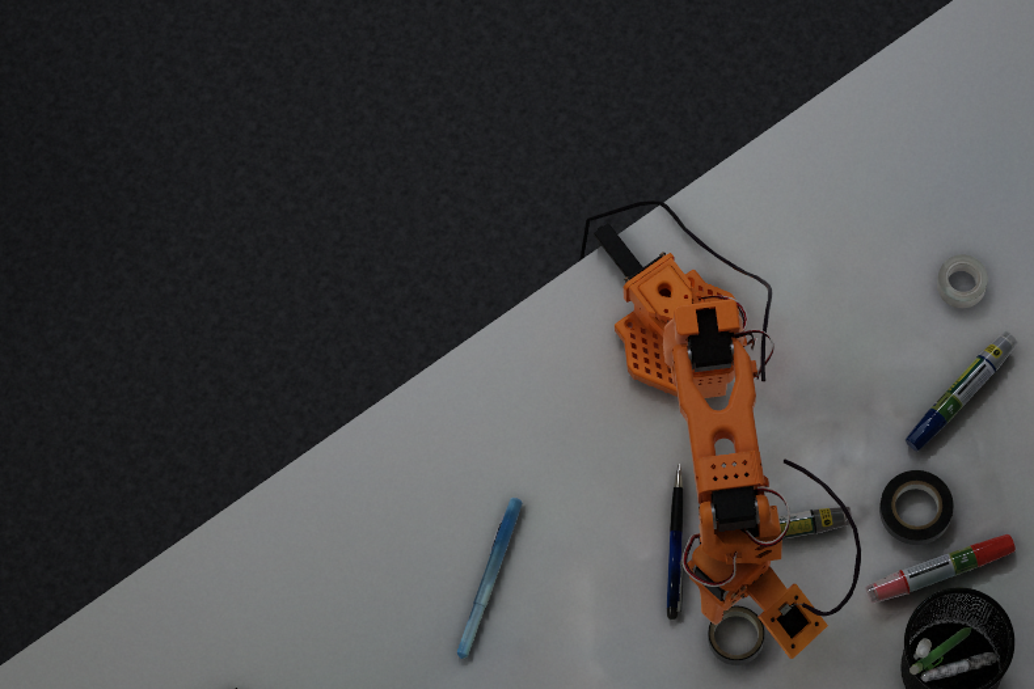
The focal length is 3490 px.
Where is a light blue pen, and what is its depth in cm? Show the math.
Location: (492, 573)
Opposite edges: (460, 658), (516, 497)
Apparent span = sqrt((516 - 460)^2 + (658 - 497)^2) = 170 px
Physical span: about 14.6 cm
Distance from the camera = focal length * physical span / apparent span = 3490 * 14.6 / 170 = 299.7 cm
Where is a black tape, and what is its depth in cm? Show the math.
Location: (915, 537)
Opposite edges: (879, 507), (953, 507)
Apparent span = 953 - 879 = 74 px
Physical span: about 6.3 cm
Distance from the camera = focal length * physical span / apparent span = 3490 * 6.3 / 74 = 297.1 cm
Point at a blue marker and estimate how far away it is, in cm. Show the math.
Location: (984, 359)
Opposite edges: (938, 415), (1012, 336)
Apparent span = sqrt((1012 - 938)^2 + (415 - 336)^2) = 108 px
Physical span: about 9.6 cm
Distance from the camera = focal length * physical span / apparent span = 3490 * 9.6 / 108 = 310.2 cm
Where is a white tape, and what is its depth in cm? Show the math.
Location: (948, 294)
Opposite edges: (962, 254), (962, 307)
Apparent span = 307 - 254 = 53 px
Physical span: about 4.7 cm
Distance from the camera = focal length * physical span / apparent span = 3490 * 4.7 / 53 = 309.5 cm
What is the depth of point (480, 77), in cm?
386.3
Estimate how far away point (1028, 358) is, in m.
3.004
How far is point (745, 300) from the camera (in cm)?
301.9
